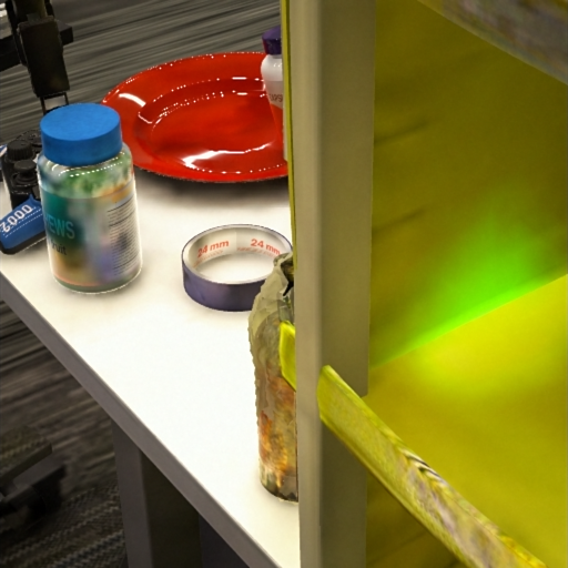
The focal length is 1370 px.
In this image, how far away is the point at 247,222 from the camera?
1144 mm

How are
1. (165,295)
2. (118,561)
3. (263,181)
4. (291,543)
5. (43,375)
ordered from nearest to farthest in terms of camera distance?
1. (291,543)
2. (165,295)
3. (263,181)
4. (118,561)
5. (43,375)

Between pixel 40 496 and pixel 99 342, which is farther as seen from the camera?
pixel 40 496

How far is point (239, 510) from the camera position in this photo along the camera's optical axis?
2.818 feet

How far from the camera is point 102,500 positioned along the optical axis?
1.93 meters

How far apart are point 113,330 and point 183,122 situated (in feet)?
1.07

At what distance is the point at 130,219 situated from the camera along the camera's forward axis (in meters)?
1.04

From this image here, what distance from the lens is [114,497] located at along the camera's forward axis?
193.2 centimetres

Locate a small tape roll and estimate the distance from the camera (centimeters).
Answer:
[230,240], 109.7 centimeters

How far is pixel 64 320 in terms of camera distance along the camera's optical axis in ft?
3.39

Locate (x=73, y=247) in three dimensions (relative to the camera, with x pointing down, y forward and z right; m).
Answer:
(-0.027, 1.035, -0.159)

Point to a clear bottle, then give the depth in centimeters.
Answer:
(75, 234), 102.7 centimeters

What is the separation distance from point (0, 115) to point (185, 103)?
5.518 ft

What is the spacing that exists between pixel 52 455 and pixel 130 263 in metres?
1.01

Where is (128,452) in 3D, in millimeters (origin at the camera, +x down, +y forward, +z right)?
(135, 1098, -125)

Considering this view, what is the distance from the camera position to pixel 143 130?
127.2 centimetres

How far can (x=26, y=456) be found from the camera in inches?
73.87

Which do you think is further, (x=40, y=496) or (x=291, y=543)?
(x=40, y=496)

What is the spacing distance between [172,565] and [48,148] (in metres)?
0.38
